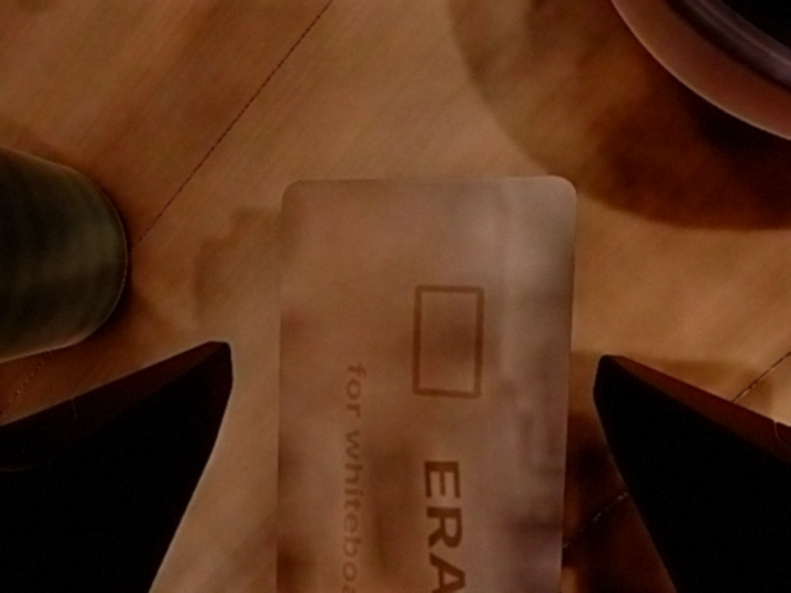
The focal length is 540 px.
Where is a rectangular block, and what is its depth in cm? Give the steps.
Location: (422, 373)
Edge pixels: (279, 382), (569, 386)
Size in the image = sqrt((569 - 279)^2 + (386 - 382)^2) = 290 px
Real size: about 5.7 cm
Depth = focal length * real size / size in the image = 540 * 5.7 / 290 = 10.6 cm
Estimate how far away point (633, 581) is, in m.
0.138
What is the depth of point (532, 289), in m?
0.099
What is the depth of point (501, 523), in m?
0.102
